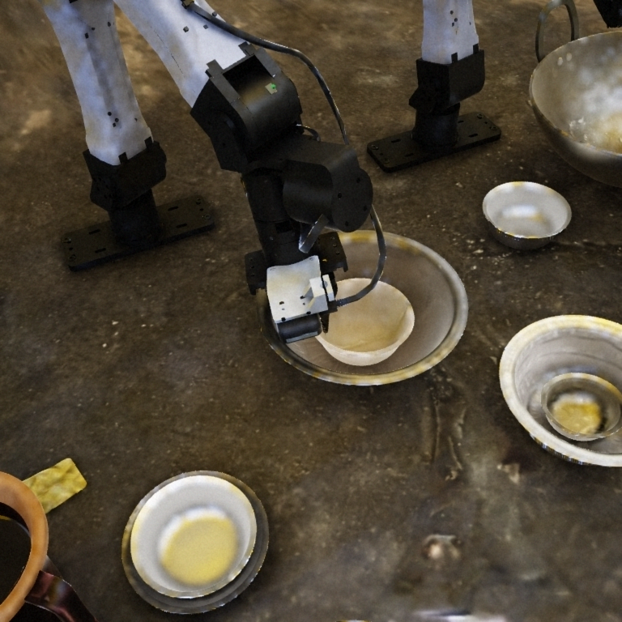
**Say the depth of the small steel bowl at <566, 399>.**
71 centimeters

**If I'm looking through this camera, how far away is pixel <51, 310>?**
83 centimeters

**checking depth order, pixel <614, 606> or pixel <620, 125> nearer the camera?**
pixel <614, 606>

**So how far away from us is pixel <523, 100> in this picture?**
109 centimeters

**What's the distance from my viewpoint to pixel <588, 286>?**
82 centimeters

